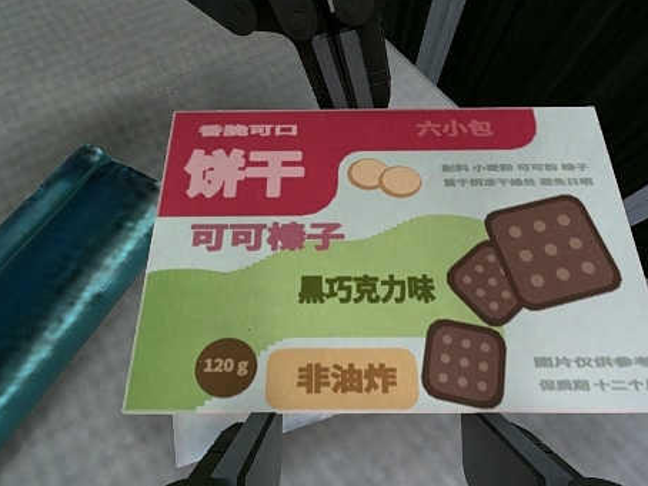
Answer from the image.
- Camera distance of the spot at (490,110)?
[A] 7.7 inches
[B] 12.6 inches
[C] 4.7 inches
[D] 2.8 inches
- [C] 4.7 inches
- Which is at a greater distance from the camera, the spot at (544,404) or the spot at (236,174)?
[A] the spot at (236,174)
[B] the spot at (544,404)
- [A] the spot at (236,174)
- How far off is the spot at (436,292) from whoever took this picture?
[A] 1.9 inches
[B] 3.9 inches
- [B] 3.9 inches
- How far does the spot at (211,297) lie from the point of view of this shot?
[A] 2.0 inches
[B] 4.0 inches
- [B] 4.0 inches
